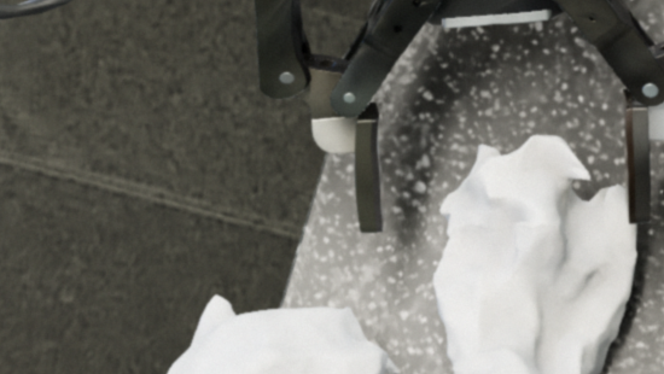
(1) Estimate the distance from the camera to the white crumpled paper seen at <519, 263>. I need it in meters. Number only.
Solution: 0.96
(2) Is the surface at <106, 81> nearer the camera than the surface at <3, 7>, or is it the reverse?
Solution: surface at <3, 7>
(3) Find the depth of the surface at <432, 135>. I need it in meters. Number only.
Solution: 1.03
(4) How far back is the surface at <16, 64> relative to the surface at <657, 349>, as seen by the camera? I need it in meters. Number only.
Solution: 0.96
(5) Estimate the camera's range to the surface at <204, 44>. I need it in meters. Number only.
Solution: 1.96
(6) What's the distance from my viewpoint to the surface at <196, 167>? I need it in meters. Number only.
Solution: 1.94
